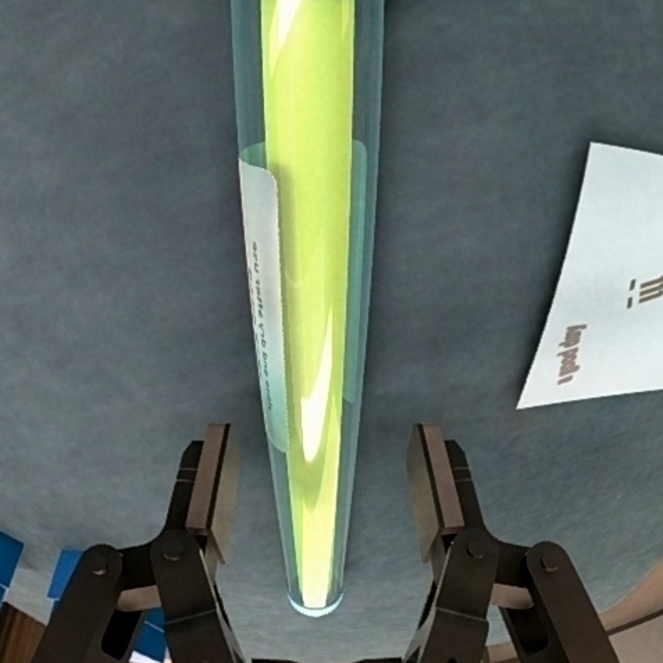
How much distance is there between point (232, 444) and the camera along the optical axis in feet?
0.419

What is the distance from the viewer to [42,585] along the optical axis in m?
0.293

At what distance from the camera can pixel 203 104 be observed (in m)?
0.092

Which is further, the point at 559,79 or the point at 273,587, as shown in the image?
the point at 273,587

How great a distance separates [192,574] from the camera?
87mm

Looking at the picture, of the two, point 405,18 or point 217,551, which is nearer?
point 405,18

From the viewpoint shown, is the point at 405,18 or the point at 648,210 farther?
the point at 648,210

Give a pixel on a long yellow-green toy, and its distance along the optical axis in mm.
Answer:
[316,324], 95 mm

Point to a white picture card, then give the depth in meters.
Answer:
(634, 268), 0.117 meters

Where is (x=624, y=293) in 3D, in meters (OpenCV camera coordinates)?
(0.094, -0.012, 0.122)

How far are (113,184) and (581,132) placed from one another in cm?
12.2

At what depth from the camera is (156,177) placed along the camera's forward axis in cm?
10.2

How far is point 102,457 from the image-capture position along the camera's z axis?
0.170m

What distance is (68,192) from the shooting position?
102 mm

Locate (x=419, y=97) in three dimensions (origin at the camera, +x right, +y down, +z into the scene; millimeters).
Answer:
(21, -54, 93)

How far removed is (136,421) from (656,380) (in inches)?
8.11

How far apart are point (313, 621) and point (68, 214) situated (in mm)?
336

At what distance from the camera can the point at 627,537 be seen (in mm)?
248

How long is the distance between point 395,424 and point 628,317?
9.1cm
